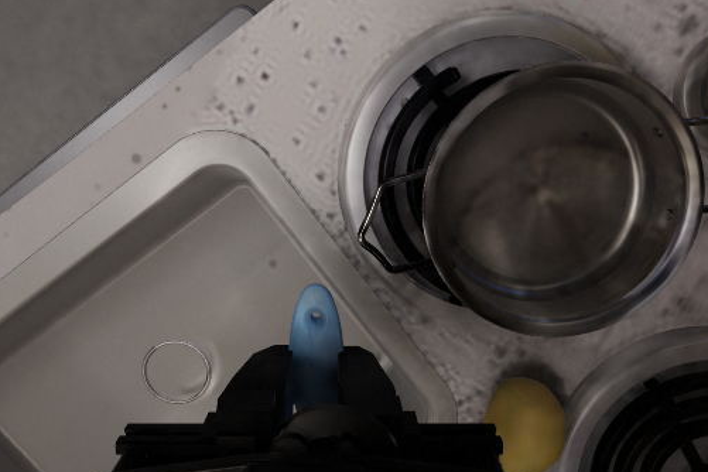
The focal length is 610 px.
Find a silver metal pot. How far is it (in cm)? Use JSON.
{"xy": [597, 250], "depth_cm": 24.8}
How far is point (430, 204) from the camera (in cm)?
21.5
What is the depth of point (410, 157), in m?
0.244
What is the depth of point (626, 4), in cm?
24.8
